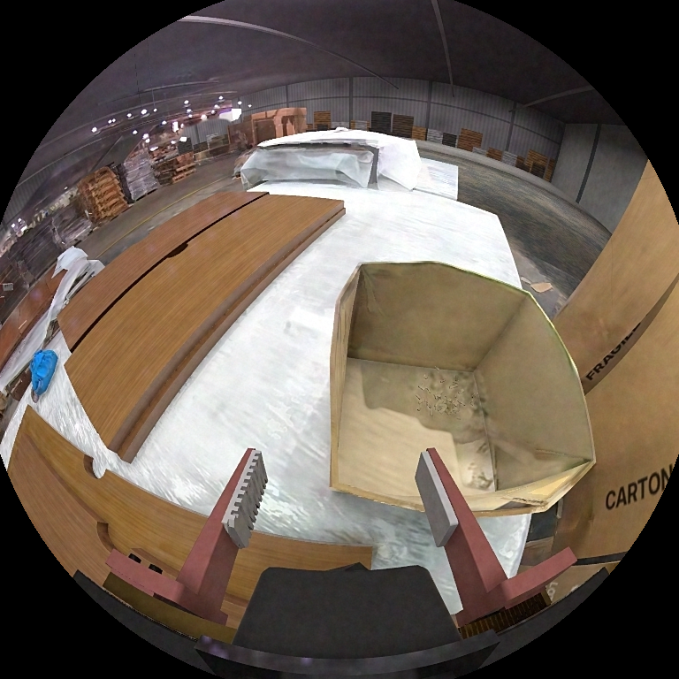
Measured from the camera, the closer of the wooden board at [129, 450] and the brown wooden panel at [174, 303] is the wooden board.
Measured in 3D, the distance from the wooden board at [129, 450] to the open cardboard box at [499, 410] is 53.7 cm.
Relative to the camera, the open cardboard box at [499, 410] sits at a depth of 27.3 cm.
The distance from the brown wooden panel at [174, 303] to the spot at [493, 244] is 90.6 cm.
